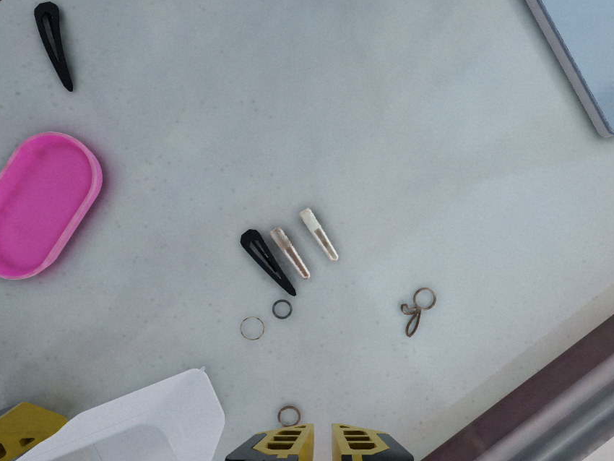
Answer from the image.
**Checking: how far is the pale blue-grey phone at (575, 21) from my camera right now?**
175 mm

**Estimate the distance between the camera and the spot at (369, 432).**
115 mm

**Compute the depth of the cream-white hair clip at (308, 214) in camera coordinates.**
196 mm

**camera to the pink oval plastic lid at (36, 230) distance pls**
219 mm

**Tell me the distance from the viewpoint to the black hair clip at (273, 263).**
205 mm

